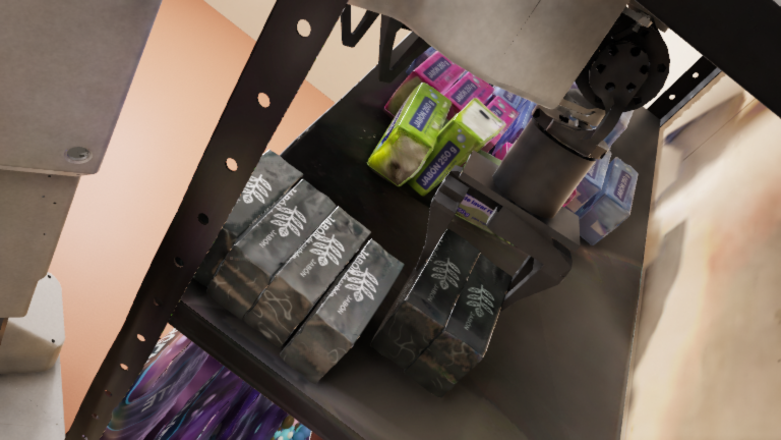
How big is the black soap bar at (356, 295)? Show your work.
Physical size ≈ 11.4 cm
Endpoints: (299, 372), (388, 253)
Size in pixels = √((388 − 299)² + (372 − 253)²) = 149 px
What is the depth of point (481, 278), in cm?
56.4
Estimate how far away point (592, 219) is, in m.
0.821
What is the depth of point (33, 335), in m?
1.600
